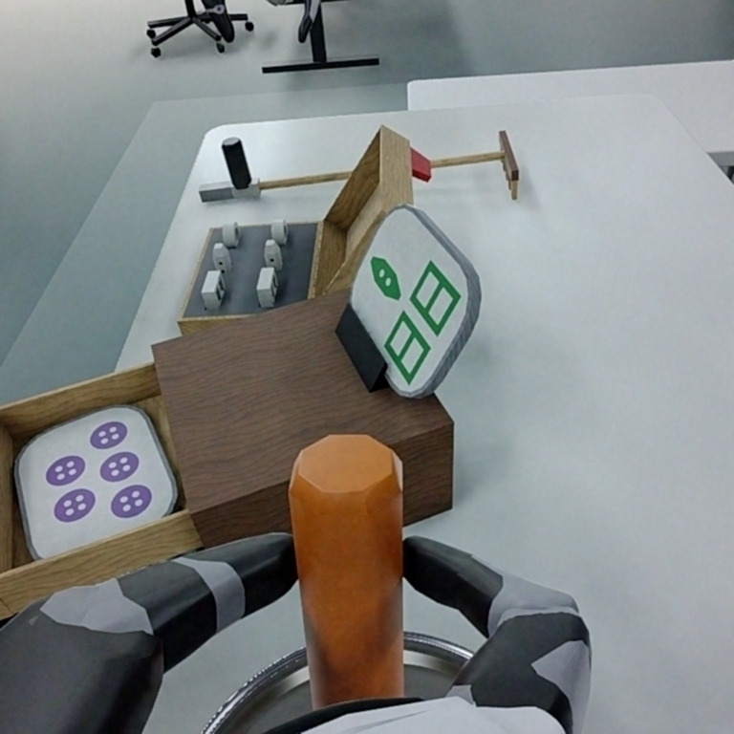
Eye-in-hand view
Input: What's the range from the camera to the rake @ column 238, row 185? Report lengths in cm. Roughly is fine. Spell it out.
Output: Seventy-five centimetres.
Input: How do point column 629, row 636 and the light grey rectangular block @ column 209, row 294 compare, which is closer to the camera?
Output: Point column 629, row 636.
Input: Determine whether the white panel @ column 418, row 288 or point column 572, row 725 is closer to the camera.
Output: Point column 572, row 725.
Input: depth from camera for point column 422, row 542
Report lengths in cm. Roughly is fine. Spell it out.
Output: Fourteen centimetres.
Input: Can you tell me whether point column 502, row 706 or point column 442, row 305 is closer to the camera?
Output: Point column 502, row 706.
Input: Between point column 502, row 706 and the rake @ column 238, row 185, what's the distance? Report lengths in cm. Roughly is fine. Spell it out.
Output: Seventy-two centimetres.
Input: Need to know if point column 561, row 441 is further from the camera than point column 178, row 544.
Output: Yes.
